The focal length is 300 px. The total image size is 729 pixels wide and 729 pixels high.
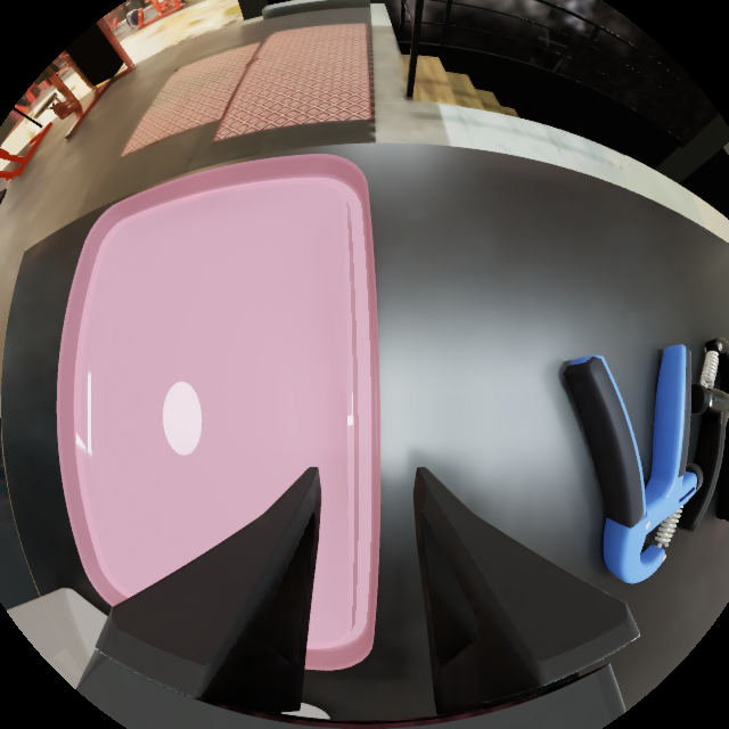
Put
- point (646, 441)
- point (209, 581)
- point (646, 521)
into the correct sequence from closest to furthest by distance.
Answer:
point (209, 581), point (646, 521), point (646, 441)

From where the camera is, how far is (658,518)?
0.09 metres

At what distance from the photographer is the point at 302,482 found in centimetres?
7.9

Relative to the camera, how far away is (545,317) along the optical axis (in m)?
0.13

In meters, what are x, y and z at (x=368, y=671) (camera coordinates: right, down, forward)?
(0.002, 0.177, 0.108)

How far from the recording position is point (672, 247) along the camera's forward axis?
0.14m

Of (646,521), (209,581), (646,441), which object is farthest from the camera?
(646,441)

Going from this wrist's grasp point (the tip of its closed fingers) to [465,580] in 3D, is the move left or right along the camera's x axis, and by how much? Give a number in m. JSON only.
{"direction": "right", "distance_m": 0.018}

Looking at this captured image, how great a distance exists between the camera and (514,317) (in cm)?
13.0

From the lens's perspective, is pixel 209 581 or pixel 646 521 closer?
pixel 209 581

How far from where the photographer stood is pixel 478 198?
13.8 cm

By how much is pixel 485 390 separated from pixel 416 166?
0.13 meters

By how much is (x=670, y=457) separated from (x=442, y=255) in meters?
0.18

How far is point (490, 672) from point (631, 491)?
0.13 m

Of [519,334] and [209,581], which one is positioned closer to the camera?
[209,581]

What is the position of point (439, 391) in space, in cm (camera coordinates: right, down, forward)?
(3.2, 1.2, 12.7)

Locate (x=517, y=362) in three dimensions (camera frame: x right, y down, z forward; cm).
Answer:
(7.1, -0.1, 12.7)

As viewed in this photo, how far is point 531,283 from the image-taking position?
132mm

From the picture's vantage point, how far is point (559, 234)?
135 millimetres

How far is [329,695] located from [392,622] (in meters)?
0.09

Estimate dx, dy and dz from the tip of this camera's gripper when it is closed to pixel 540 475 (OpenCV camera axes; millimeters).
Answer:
(84, 14, 25)

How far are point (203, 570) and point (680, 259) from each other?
0.32m

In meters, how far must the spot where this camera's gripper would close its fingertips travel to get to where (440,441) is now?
0.04

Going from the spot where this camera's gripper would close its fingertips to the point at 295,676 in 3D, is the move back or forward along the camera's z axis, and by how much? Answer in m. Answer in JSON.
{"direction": "back", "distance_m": 0.050}

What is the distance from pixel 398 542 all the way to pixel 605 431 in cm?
10.7

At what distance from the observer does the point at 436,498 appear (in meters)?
0.07
